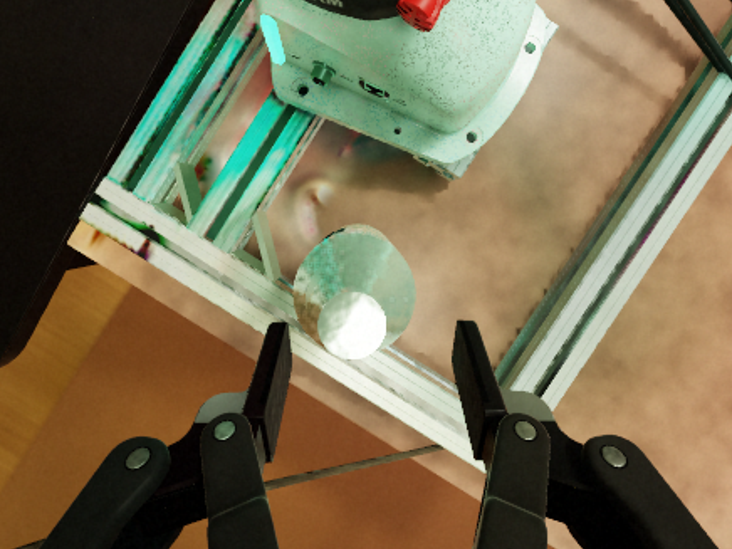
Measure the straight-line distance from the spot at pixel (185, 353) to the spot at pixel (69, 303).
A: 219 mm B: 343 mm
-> B
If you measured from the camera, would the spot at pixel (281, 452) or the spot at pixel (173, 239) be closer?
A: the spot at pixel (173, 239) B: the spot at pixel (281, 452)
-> A
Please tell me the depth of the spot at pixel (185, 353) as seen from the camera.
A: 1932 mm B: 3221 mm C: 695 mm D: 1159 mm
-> D
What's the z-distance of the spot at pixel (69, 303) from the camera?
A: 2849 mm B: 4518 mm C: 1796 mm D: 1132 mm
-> D
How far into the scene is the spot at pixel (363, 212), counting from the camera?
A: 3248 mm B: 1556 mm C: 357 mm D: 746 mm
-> C
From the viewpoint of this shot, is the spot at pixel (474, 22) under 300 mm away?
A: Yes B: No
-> A
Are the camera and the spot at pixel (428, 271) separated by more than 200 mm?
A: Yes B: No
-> A
